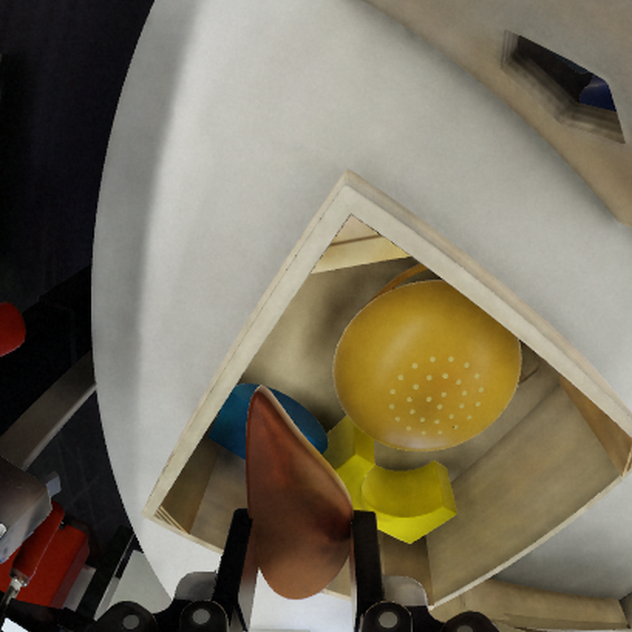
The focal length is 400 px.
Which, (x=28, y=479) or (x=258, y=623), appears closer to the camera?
(x=28, y=479)

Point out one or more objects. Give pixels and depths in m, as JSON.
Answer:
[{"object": "orange-brown toy food", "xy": [297, 566], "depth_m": 0.113}, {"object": "toy bun", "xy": [447, 357], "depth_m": 0.121}]

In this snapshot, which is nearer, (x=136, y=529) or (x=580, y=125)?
(x=580, y=125)

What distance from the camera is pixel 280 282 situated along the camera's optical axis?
0.272 feet

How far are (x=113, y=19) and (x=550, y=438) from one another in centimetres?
112.6

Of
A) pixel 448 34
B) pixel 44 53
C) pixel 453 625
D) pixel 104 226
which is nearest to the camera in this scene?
pixel 453 625

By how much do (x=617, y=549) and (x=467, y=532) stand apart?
0.206 meters

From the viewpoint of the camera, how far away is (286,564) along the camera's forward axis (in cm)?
11.3

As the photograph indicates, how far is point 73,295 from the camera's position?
329mm

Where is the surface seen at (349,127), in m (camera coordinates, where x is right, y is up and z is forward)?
(0.011, 0.064, 0.125)

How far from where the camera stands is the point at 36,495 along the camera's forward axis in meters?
0.113

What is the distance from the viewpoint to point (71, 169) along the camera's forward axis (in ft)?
2.837

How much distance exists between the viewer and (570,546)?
0.211m

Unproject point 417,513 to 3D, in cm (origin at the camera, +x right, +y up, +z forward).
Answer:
(4.4, -8.5, 15.3)

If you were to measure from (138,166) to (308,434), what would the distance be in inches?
4.88

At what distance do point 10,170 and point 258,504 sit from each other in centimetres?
125.2

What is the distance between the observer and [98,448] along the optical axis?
4.181 feet

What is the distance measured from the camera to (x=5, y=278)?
39.97 inches
